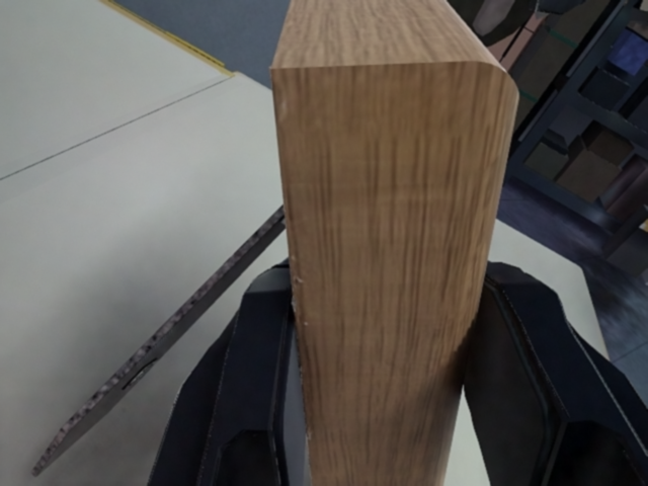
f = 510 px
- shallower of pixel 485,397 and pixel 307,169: Pixel 307,169.
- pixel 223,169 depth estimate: 36.6 centimeters.
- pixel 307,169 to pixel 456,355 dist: 3.9 centimeters.
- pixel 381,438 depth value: 8.8 centimeters.
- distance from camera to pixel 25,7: 42.4 centimeters.
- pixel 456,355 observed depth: 7.8 centimeters.
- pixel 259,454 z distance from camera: 5.7 centimeters.
